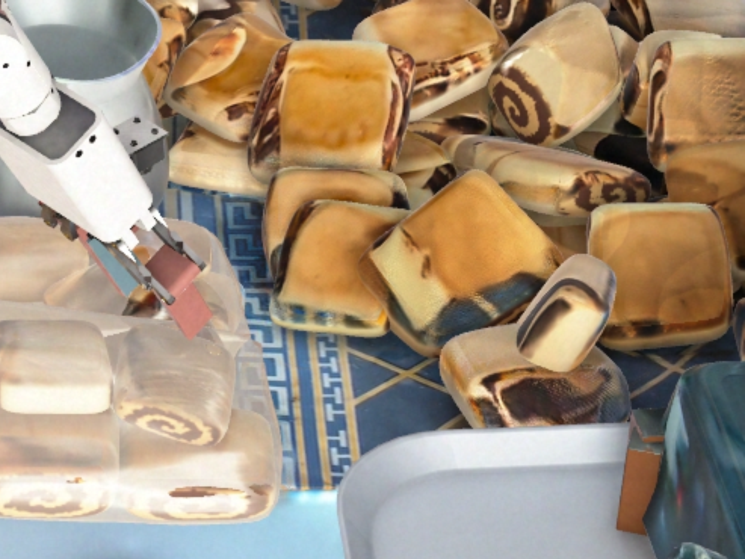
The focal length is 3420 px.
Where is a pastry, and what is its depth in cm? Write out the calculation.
Position in the image: (676, 271)
Endpoints: (653, 204), (666, 347)
Span in the image = √((666 − 653)² + (347 − 204)²) = 144 px
True span ≈ 10.9 cm
Depth = focal length × true span ÷ span in the image = 3420 × 10.9 ÷ 144 = 258.9 cm
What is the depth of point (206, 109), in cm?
265.0
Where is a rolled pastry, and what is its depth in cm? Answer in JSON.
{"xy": [571, 316], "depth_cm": 234.4}
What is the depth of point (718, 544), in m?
2.04
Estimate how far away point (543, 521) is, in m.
2.19
